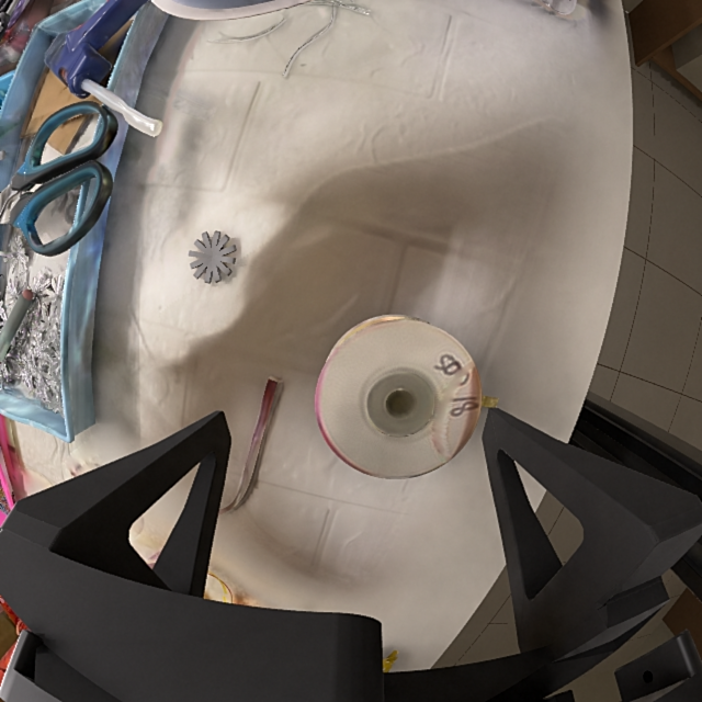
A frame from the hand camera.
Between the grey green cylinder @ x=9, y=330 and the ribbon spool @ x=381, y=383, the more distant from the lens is the grey green cylinder.
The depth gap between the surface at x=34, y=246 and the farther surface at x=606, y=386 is 80 centimeters.
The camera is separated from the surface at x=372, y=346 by 14 centimeters.
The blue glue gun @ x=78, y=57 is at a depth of 12 centimeters.
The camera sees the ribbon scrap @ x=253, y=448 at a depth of 20 centimeters.
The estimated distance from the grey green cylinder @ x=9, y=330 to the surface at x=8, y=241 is 8 centimeters.
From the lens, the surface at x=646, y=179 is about 81 centimeters away.
